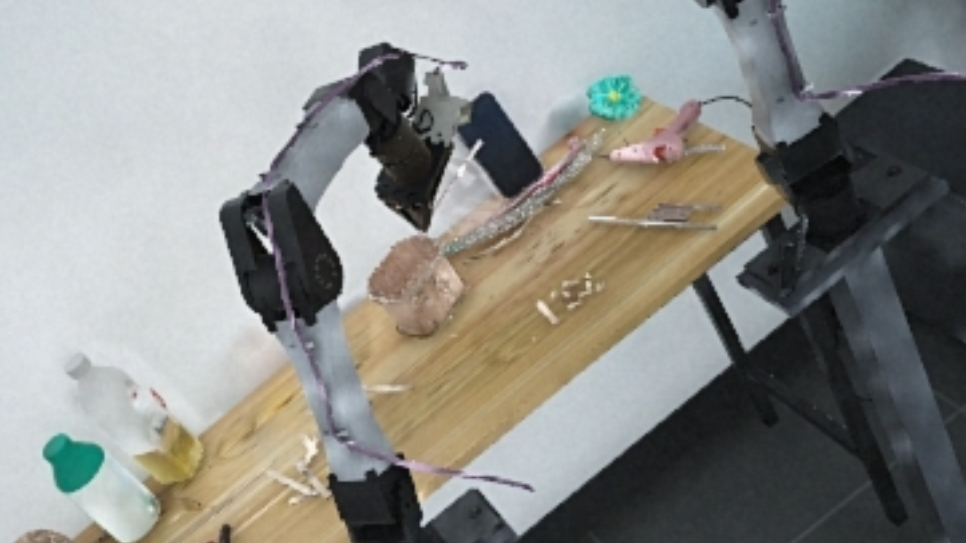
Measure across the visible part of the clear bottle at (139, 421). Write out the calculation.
Actual span ≈ 9.1 cm
Edge pixels: (117, 444), (163, 398)
Span in pixels = √((163 - 117)² + (444 - 398)²) = 65 px
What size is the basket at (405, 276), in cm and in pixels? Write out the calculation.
Actual span ≈ 12.3 cm
Edge pixels: (388, 256), (449, 317)
Span in pixels = √((449 - 388)² + (317 - 256)²) = 86 px
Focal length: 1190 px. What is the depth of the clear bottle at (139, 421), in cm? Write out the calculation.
Depth = focal length · actual span / span in pixels = 1190 · 9.1 / 65 = 166.6 cm
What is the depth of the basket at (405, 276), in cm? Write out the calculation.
Depth = focal length · actual span / span in pixels = 1190 · 12.3 / 86 = 170.2 cm
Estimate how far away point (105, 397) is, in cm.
163.3
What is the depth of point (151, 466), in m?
1.74
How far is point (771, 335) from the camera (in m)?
2.19
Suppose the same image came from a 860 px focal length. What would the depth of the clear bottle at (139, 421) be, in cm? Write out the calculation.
Depth = focal length · actual span / span in pixels = 860 · 9.1 / 65 = 120.4 cm
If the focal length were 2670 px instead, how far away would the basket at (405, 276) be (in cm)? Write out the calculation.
Depth = focal length · actual span / span in pixels = 2670 · 12.3 / 86 = 381.9 cm
